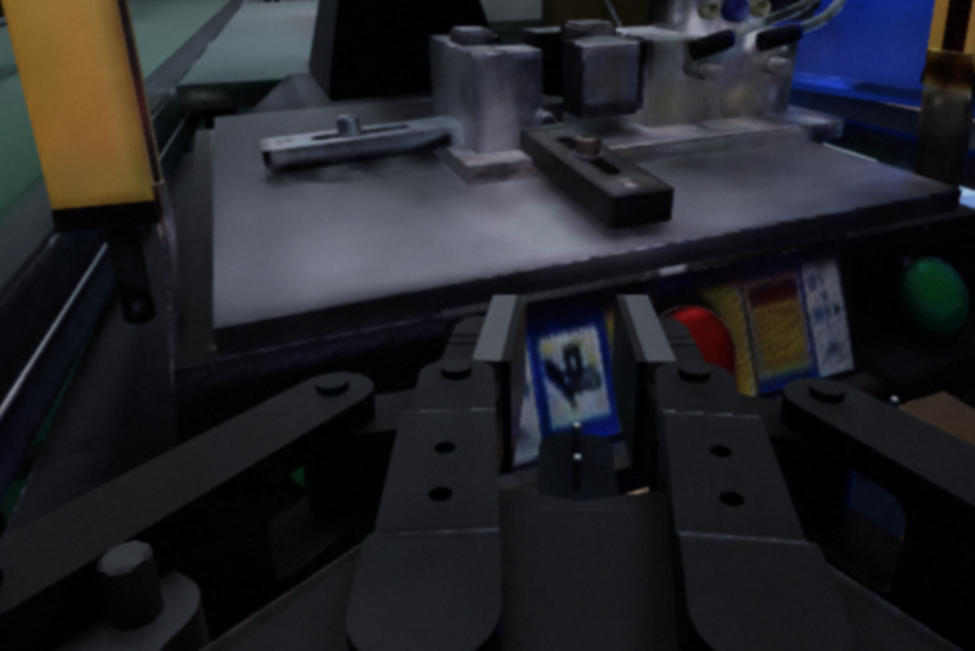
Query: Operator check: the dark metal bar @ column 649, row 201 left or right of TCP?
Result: Right
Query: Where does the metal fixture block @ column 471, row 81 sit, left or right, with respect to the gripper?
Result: Left
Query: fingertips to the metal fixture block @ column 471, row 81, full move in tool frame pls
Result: 4.9 cm to the left, then 4.5 cm up, then 25.0 cm forward
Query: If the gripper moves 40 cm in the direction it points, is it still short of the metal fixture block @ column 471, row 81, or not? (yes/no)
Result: No
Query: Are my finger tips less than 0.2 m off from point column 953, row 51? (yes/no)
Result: No
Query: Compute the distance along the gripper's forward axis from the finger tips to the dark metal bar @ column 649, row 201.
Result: About 16.2 cm
